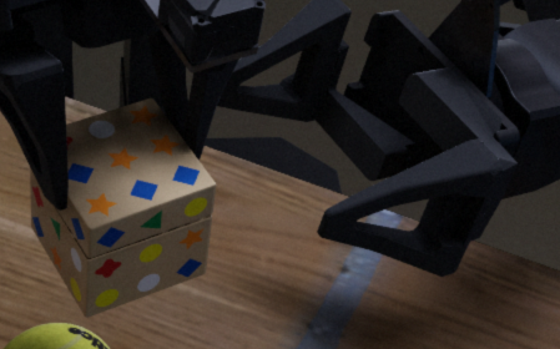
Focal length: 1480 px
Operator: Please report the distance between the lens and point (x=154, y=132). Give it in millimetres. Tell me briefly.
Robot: Looks like 598mm.
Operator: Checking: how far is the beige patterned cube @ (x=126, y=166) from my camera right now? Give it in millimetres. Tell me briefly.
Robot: Close to 583mm.
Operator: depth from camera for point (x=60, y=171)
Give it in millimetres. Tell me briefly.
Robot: 557mm or so.
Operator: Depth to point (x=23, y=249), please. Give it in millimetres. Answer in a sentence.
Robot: I'd estimate 841mm.
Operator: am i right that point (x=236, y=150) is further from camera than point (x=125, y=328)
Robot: Yep
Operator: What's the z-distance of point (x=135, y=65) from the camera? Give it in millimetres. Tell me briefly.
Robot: Roughly 1292mm from the viewpoint.
